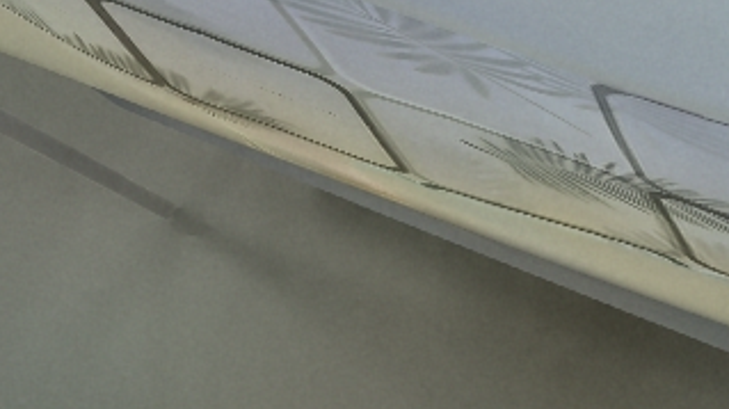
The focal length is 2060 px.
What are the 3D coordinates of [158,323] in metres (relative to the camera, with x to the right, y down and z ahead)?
(-0.250, 0.144, 2.492)

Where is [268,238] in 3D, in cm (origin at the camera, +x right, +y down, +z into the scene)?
(-11.5, 4.1, 247.5)

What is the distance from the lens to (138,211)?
8.295ft

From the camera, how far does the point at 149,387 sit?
2479 mm

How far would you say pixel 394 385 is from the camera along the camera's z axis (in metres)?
2.397

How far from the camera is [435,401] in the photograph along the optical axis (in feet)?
7.809

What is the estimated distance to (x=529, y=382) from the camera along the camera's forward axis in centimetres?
235.5

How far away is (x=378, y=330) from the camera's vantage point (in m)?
2.415

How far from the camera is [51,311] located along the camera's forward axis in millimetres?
2534

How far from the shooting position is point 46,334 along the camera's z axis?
2530 millimetres

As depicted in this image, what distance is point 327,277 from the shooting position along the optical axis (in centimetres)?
244.5

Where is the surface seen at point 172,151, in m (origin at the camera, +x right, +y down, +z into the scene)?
(-0.236, -0.065, 2.531)
